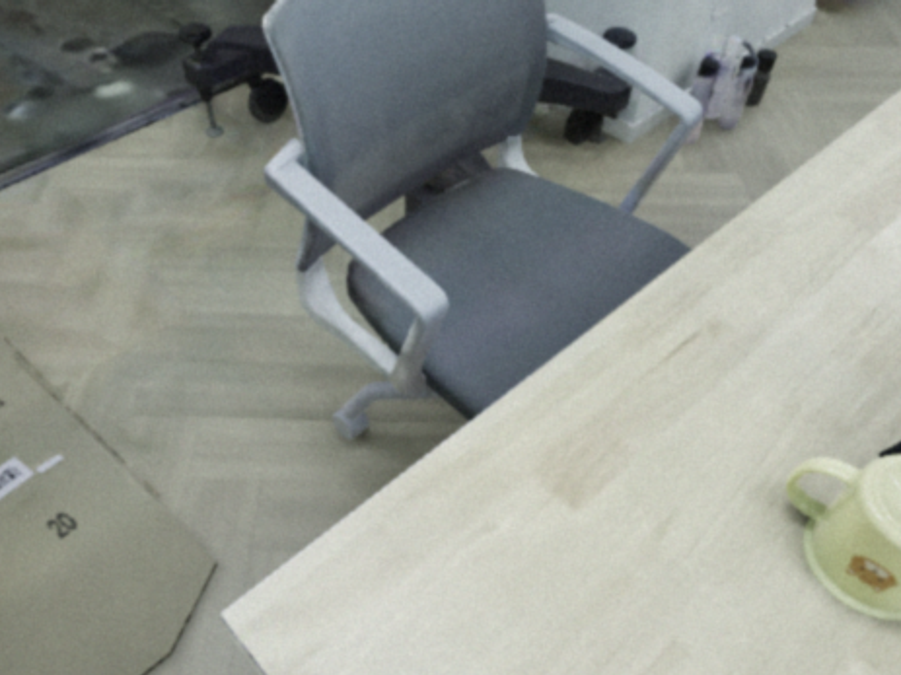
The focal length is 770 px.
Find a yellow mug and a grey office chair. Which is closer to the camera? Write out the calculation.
Yellow mug: at (847, 557), depth ~ 54.5 cm
Grey office chair: at (347, 84), depth ~ 95.9 cm
Depths: 54.5 < 95.9
Answer: yellow mug
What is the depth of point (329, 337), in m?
1.658
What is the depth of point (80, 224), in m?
1.883
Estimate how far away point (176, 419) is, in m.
1.514
